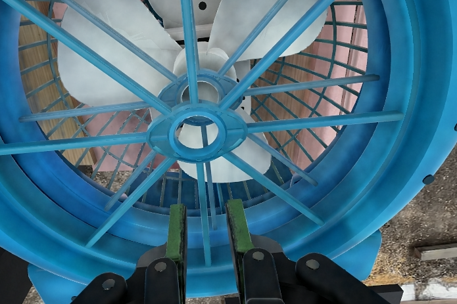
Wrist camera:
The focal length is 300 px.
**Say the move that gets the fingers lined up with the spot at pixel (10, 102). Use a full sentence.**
For the TCP to aim directly at the spot at pixel (10, 102), the required in-plane correction is 0.108 m left and 0.057 m up.

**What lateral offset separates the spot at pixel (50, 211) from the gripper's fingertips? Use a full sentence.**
The off-center distance of the spot at pixel (50, 211) from the gripper centerline is 0.091 m left.

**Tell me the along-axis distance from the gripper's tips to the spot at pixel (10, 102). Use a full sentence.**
The along-axis distance from the fingertips to the spot at pixel (10, 102) works out to 0.032 m.

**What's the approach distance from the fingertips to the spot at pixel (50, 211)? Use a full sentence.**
Measured along the approach axis, the fingertips are short of the spot at pixel (50, 211) by 0.020 m.

